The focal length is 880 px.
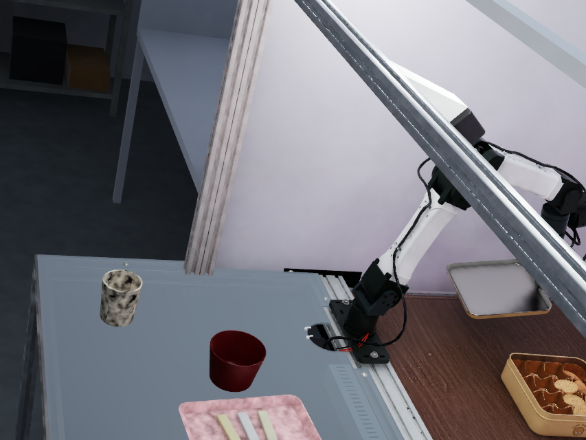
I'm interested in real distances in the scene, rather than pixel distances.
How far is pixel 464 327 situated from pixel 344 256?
311 millimetres

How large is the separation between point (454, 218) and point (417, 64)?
40.9 centimetres

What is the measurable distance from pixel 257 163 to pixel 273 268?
274 millimetres

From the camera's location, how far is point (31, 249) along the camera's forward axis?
10.464ft

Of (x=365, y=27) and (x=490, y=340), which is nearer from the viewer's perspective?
(x=365, y=27)

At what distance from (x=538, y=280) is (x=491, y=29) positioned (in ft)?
3.863

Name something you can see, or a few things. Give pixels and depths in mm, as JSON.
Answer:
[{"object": "utensil", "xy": [263, 416], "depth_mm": 1538}, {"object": "rectangular box lid", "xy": [506, 289], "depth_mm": 1939}, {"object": "dark red tub", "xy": [245, 349], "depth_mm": 1646}, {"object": "beige cookie box", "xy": [529, 405], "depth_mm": 1718}, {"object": "mug", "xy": [119, 299], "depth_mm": 1641}]

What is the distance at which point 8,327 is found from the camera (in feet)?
9.143

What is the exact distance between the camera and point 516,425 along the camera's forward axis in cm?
171.0

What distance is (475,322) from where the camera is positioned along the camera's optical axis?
6.572ft

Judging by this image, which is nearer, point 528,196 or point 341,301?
point 341,301

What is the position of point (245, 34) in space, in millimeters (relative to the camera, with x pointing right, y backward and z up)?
(-88, -1645, 345)

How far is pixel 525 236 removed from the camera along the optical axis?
76.0 cm

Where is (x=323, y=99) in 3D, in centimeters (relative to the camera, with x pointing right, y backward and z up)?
(6.1, -179.3, 24.5)

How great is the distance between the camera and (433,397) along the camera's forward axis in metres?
1.726

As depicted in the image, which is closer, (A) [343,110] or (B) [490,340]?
(A) [343,110]

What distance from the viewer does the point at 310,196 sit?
190.8cm

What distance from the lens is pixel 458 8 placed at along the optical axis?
1.768 meters
